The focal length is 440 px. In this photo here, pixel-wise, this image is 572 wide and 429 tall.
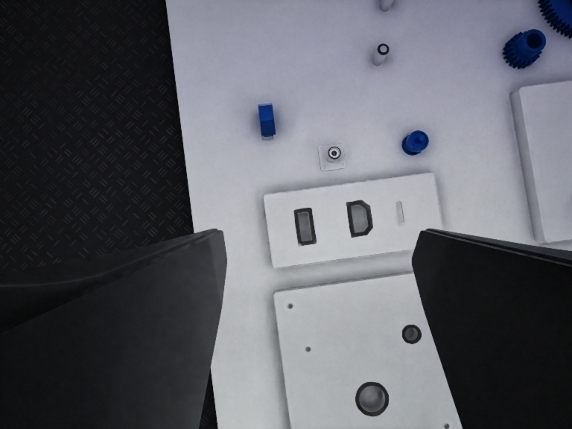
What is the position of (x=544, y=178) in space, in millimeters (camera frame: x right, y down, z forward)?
(172, -24, 293)

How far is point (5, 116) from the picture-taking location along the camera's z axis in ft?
1.024

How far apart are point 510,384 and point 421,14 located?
0.306 meters

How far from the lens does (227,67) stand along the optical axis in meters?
0.310

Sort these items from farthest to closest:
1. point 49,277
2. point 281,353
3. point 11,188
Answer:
point 11,188 → point 281,353 → point 49,277

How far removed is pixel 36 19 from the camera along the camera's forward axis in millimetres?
317

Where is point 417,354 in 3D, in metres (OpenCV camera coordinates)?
(0.086, 0.092, 0.289)

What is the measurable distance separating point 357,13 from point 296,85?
6.8 centimetres

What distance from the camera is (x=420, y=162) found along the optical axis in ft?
1.005

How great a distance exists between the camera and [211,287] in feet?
0.287

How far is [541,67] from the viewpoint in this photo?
312 mm

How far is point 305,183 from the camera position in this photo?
1.000ft

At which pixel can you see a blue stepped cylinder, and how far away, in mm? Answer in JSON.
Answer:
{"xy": [413, 144], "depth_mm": 294}

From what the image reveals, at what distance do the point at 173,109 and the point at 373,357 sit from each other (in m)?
0.219

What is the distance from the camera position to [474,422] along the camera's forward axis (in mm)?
77

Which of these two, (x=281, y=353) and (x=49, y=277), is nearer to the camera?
(x=49, y=277)

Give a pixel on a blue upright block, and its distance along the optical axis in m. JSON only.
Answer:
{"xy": [264, 115], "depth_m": 0.281}

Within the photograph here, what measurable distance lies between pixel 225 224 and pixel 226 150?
0.168 feet

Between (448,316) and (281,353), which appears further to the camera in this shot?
(281,353)
